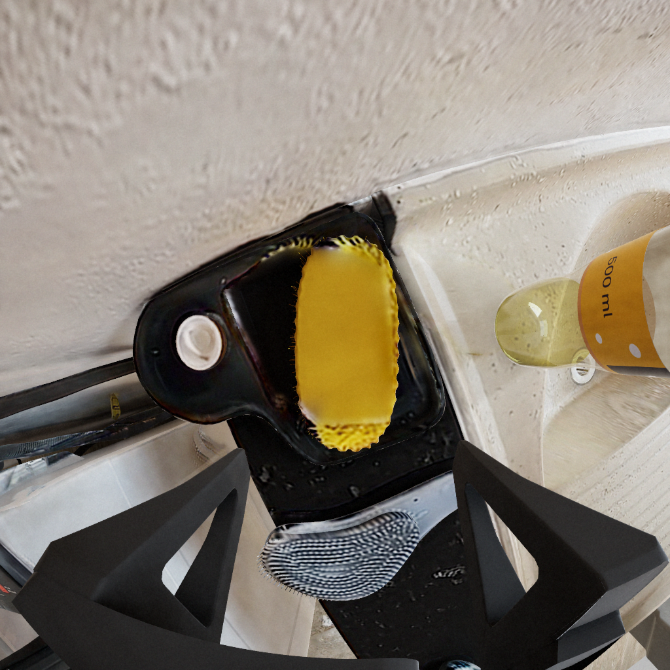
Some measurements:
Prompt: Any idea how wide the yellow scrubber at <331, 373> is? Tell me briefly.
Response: About 2.2 inches across.

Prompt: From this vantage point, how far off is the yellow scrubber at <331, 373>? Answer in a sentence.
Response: Its depth is about 7.1 inches.

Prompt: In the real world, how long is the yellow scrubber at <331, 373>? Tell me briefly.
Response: Probably 4.8 inches.

